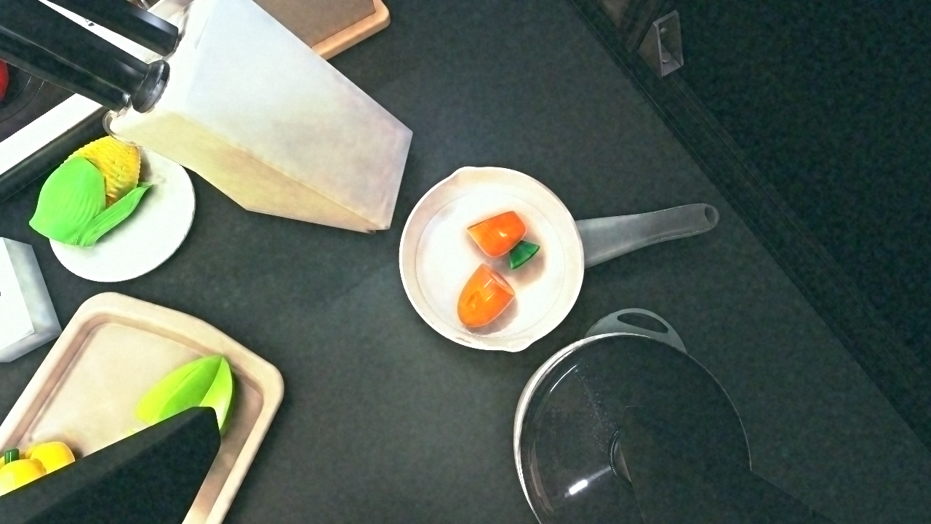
Along whichever side is longest, how long is the green husk leaf at (63, 215)? (Unit: meters) Just the number.

0.054

Which is closest to the camera between the green husk leaf at (63, 215) and the sharpening steel?

sharpening steel

how far away is the toy kitchen knife at (137, 22) from the camera in this shot
(Unit: meters) Just the number.

0.172

Camera distance of the white knife block at (221, 89)? (Unit: meters) Just the number.

0.190

